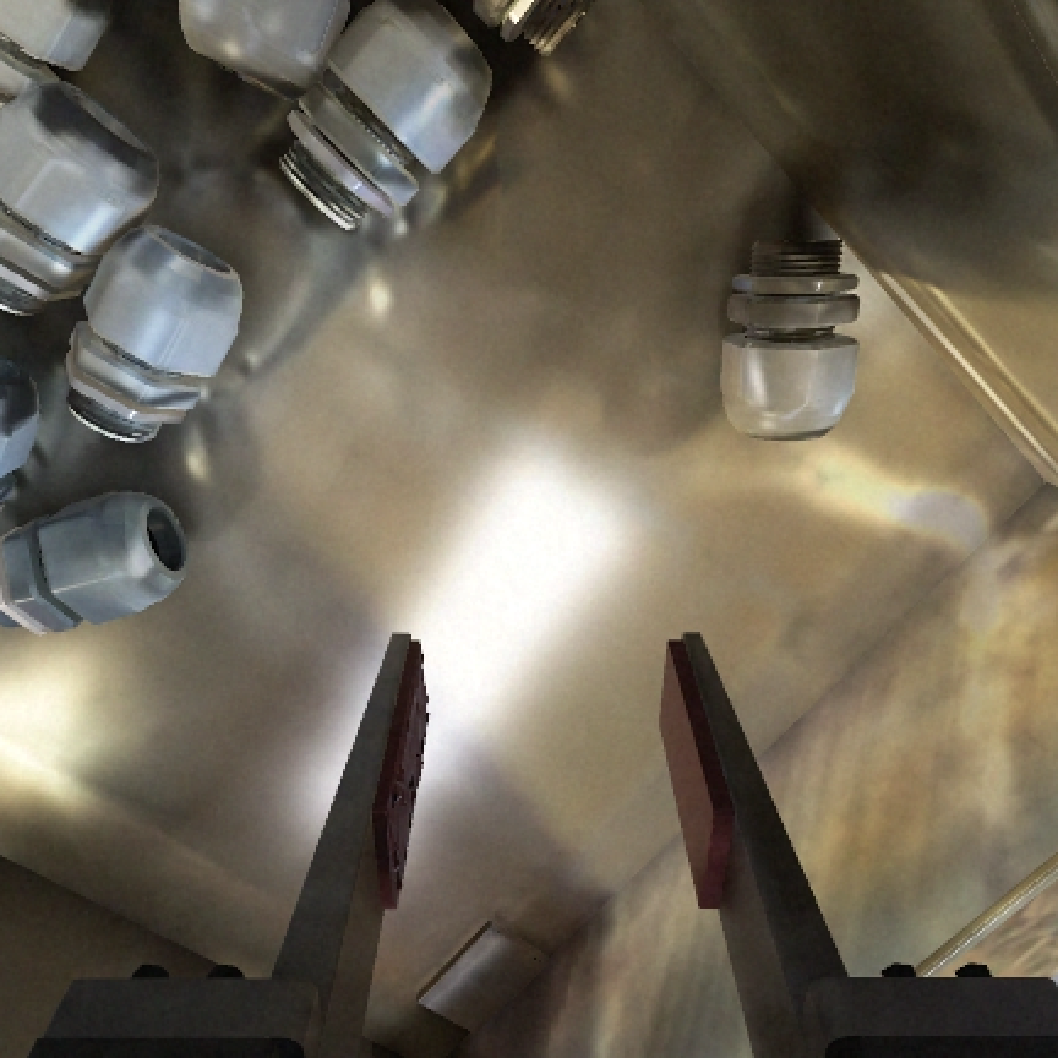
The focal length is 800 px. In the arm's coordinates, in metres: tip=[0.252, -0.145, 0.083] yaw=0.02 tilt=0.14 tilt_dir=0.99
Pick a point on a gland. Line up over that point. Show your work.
Gland: at (787, 280)
Where the gripper would land: (518, 536)
Gap right in the image: about 0.059 m
Gap up in the image: about 0.071 m
Image right, in the arm's axes = (cos(yaw), sin(yaw)) = (cos(0.02), sin(0.02)) = (1.000, 0.020)
Image up, in the arm's axes = (-sin(yaw), cos(yaw)) = (-0.020, 1.000)
Move = gap right * image right + gap up * image up = 0.059 * (1.000, 0.020) + 0.071 * (-0.020, 1.000) = (0.058, 0.072) m
Goal = tip + move = (0.252, -0.145) + (0.058, 0.072) = (0.310, -0.073) m
Distance to move = sqrt(0.058^2 + 0.072^2) = 0.092 m
Lined up before moving (within 0.02 m)? 0.092 >= 0.02, so no
